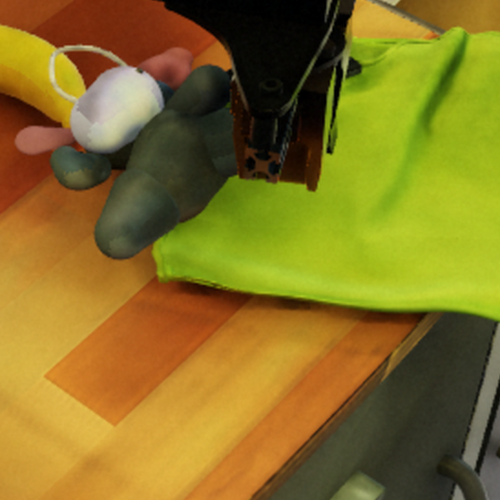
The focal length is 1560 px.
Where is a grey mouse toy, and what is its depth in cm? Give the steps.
Position in the image: (165, 123)
Edge pixels: (62, 184), (211, 64)
Size in the image = sqrt((211 - 62)**2 + (184 - 64)**2) = 191 px
Actual size ~ 5.8 cm
Depth = focal length * actual size / size in the image = 1560 * 5.8 / 191 = 47.4 cm
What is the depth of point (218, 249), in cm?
51.2
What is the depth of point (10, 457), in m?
0.47
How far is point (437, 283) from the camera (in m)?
0.49
